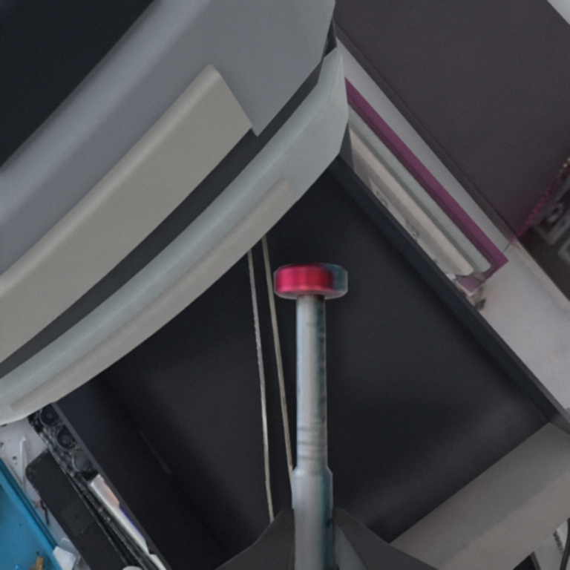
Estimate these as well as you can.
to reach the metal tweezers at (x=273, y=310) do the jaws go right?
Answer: no
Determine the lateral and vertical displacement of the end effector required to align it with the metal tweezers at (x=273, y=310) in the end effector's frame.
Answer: 0.4 inches to the left, then 1.8 inches up
